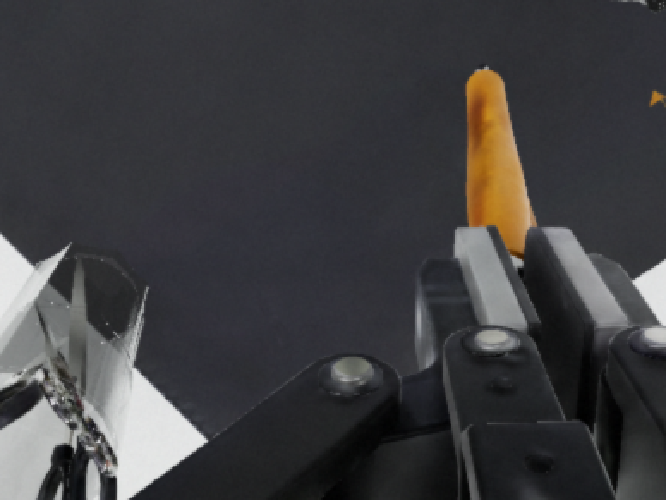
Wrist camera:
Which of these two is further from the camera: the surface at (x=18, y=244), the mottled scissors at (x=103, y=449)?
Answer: the surface at (x=18, y=244)
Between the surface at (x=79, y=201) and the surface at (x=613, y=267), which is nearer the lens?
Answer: the surface at (x=613, y=267)
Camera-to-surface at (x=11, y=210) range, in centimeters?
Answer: 50 cm
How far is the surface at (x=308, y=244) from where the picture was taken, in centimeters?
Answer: 50 cm
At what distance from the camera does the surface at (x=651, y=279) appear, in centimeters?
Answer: 52 cm
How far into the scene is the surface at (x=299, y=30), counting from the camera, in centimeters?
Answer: 45 cm
